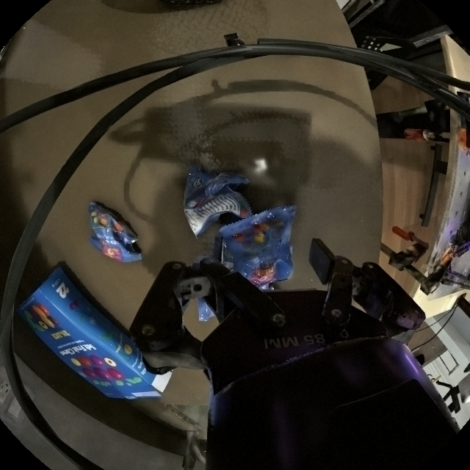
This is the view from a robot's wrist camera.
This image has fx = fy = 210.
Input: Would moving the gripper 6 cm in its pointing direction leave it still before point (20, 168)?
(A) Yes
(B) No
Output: (B) No
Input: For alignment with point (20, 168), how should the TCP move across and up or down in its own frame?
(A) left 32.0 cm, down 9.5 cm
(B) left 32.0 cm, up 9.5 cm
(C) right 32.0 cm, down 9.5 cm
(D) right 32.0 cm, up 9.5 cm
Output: (B) left 32.0 cm, up 9.5 cm
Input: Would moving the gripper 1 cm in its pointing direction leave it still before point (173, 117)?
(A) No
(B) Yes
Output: (B) Yes
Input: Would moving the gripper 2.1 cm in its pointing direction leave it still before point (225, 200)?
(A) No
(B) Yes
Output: (A) No
